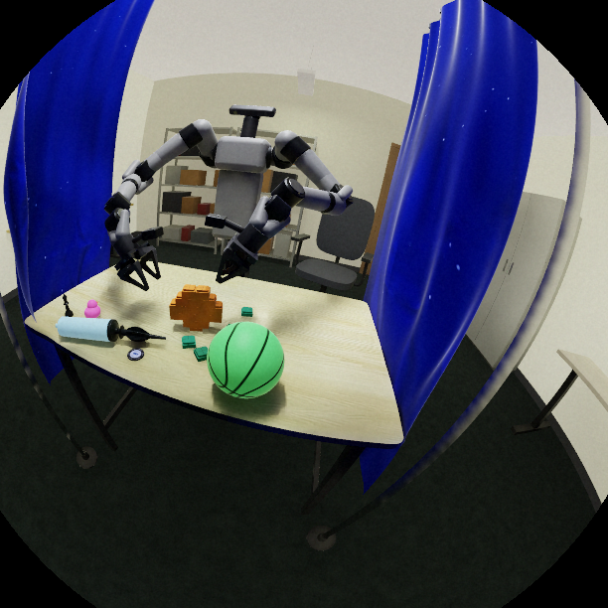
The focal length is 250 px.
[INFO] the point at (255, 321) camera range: 659 millimeters
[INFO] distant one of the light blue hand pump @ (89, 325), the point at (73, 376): the point at (73, 376)
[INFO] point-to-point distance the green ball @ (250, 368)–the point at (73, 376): 728 millimeters
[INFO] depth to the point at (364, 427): 409 millimeters
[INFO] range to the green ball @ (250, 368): 354 millimeters
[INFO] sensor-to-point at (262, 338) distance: 384 millimeters
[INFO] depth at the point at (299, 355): 569 millimeters
